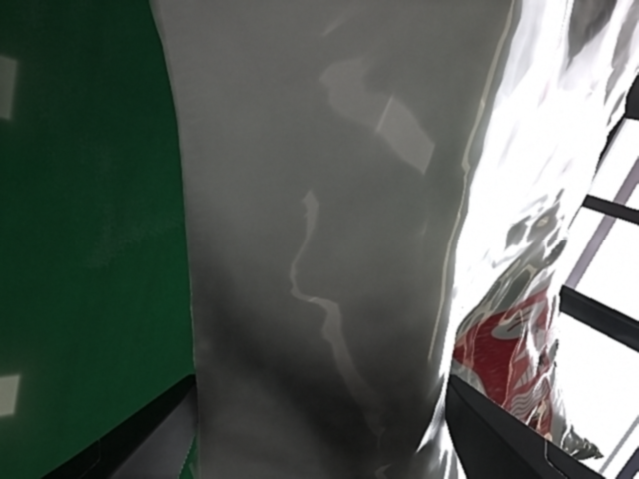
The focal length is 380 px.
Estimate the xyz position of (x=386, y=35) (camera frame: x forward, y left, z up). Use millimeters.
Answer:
(64, -11, 35)

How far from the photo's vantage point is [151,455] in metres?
0.091

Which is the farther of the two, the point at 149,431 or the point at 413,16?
the point at 149,431

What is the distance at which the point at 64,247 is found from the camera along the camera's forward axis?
26.2 cm

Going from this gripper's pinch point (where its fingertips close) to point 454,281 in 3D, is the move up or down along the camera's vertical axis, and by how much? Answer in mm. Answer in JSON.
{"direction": "up", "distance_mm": 37}

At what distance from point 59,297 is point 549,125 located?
313mm

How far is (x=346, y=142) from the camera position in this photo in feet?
0.231

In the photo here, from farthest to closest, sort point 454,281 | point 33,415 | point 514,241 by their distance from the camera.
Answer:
point 33,415 → point 514,241 → point 454,281

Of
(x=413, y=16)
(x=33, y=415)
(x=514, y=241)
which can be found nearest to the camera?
(x=413, y=16)

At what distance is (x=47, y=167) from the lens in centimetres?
23.8

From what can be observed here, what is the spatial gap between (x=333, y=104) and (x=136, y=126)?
0.774 feet

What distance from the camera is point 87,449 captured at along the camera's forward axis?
0.084 m

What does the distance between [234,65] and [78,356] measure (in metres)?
0.316

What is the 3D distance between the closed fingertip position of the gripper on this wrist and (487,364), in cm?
8.7

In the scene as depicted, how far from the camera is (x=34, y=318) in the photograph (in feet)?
0.883

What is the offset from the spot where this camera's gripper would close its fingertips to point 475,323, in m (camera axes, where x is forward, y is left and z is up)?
(0.040, -0.065, 0.010)

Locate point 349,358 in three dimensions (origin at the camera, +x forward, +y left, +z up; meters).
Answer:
(0.089, -0.007, -0.028)

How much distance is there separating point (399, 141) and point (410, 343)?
0.047m

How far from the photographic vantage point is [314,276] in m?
0.082

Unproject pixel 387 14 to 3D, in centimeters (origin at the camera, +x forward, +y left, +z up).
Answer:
(6.3, -1.1, 3.8)

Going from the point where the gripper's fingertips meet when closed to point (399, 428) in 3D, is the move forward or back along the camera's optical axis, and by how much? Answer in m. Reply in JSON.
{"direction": "back", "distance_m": 0.025}

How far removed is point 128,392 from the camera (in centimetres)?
34.4

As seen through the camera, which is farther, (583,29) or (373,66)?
(583,29)

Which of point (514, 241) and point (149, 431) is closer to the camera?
point (149, 431)

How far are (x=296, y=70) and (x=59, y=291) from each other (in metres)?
0.283

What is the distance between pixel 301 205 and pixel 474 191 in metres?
0.037

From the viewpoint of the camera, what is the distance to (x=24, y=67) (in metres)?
0.212
